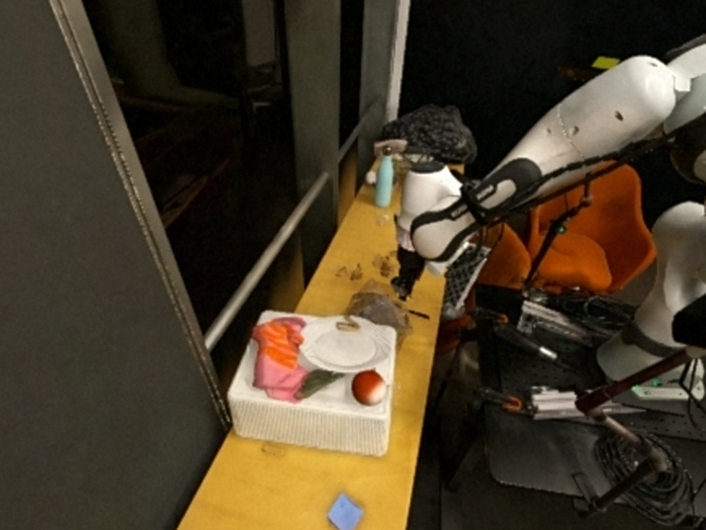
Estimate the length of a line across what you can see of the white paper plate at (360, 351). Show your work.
Actual size ≈ 21.4 cm
Edge pixels: (302, 343), (392, 343)
Apparent size = 392 − 302 = 90 px
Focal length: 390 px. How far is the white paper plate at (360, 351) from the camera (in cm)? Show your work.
Depth = focal length × actual size ÷ apparent size = 390 × 21.4 ÷ 90 = 92.7 cm
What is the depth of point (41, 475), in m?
0.502
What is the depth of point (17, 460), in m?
0.464
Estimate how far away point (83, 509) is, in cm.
58.9
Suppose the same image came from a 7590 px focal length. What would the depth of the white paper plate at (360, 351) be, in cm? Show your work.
Depth = focal length × actual size ÷ apparent size = 7590 × 21.4 ÷ 90 = 1804.7 cm
